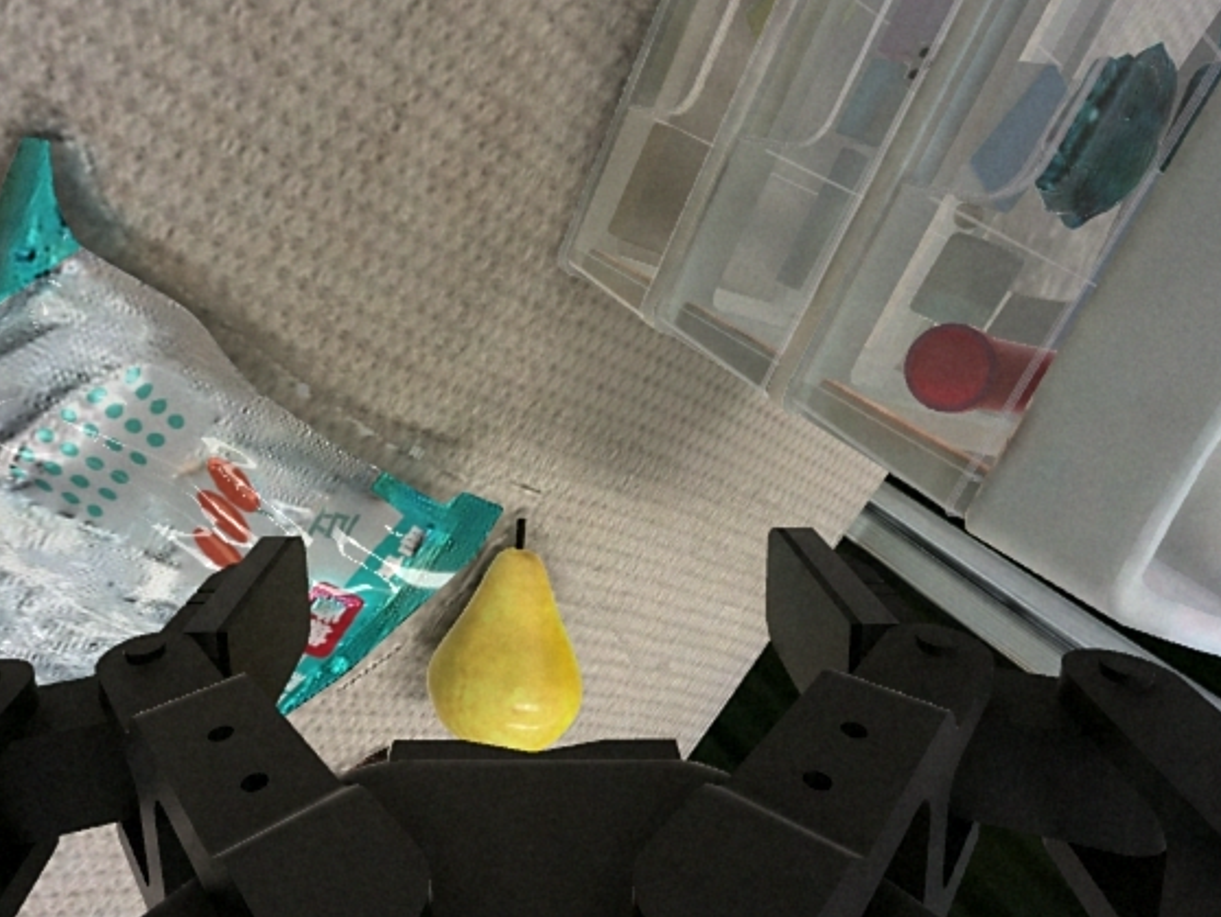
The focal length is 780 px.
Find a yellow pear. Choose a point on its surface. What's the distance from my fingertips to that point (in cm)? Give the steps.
Where the fingertips would meet: at (534, 568), depth ≈ 15.1 cm
Yellow pear: at (530, 703), depth ≈ 33.6 cm
Forward = object depth - fingertip depth = 33.6 - 15.1 = 18.5 cm
Right of the fingertips ≈ 0.6 cm
Down from the fingertips ≈ 10.7 cm
Straight-line distance = √(forward² + right² + down²) = √(18.5² + 0.6² + 10.7²) = 21.4 cm
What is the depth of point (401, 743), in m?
0.086
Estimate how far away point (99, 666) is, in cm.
9.9
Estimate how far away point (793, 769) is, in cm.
7.0
